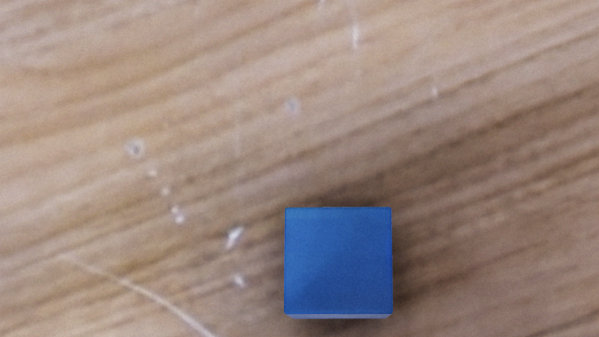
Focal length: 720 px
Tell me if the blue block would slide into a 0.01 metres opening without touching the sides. no
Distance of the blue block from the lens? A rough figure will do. 0.17 metres
